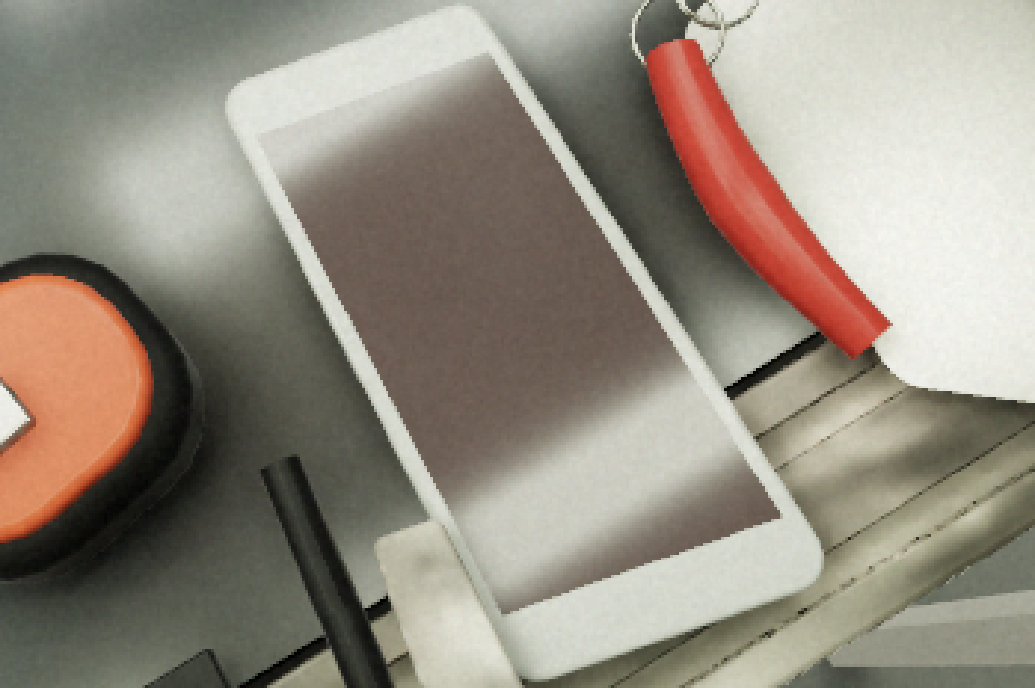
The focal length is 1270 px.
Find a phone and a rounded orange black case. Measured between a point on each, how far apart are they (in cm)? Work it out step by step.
Phone: at (496, 312), depth ≈ 30.2 cm
Rounded orange black case: at (72, 378), depth ≈ 28.4 cm
Gap across the image ≈ 9.8 cm
Depth gap = 30.2 - 28.4 = 1.8 cm
Straight-line distance = sqrt(gap across the image^2 + depth gap^2) = sqrt(9.8^2 + 1.8^2) = 10.0 cm
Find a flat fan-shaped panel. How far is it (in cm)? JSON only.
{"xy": [894, 149], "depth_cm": 30.6}
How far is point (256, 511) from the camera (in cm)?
30.4
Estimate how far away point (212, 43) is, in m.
0.34
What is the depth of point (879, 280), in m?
0.30
